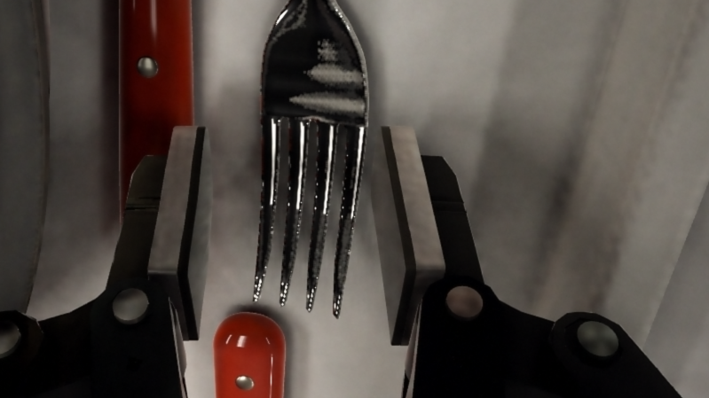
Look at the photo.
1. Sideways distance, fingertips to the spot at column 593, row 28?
right: 59 millimetres
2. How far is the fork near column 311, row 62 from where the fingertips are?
20 millimetres
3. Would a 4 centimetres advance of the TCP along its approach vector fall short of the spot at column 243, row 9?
no
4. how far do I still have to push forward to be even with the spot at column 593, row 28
10 millimetres
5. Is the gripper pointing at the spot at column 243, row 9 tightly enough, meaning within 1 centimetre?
no
